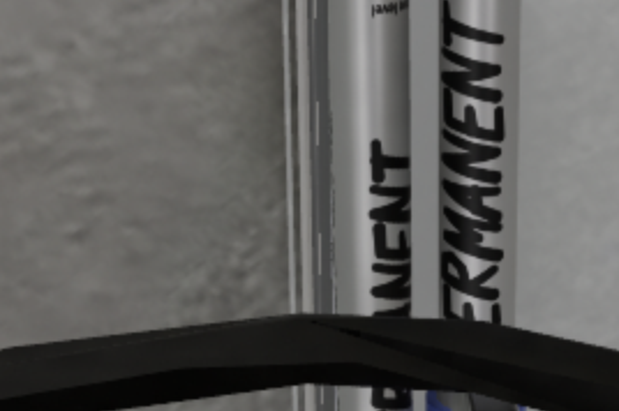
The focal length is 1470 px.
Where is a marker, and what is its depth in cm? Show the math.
Location: (479, 5)
Opposite edges: (438, 26), (519, 26)
Span in pixels = 519 - 438 = 81 px
Actual span ≈ 1.2 cm
Depth = focal length · actual span / span in pixels = 1470 · 1.2 / 81 = 21.8 cm
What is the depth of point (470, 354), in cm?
9.2
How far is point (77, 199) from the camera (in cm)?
25.5
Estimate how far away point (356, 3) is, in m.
0.223
